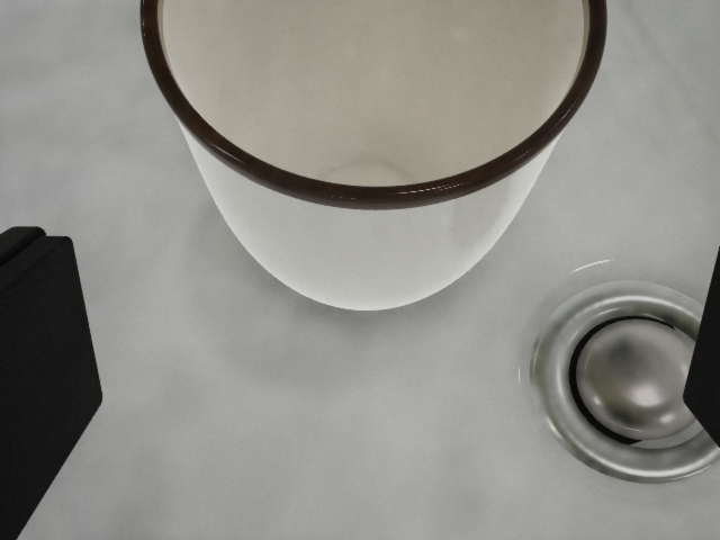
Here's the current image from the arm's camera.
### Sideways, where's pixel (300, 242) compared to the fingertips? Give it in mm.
Left: 15 millimetres

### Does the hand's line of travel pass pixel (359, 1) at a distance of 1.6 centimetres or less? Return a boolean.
False

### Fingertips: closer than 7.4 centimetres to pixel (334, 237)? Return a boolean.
True

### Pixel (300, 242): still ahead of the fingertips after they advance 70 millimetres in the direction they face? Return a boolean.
False

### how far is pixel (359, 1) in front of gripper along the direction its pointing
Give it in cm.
10.2 centimetres

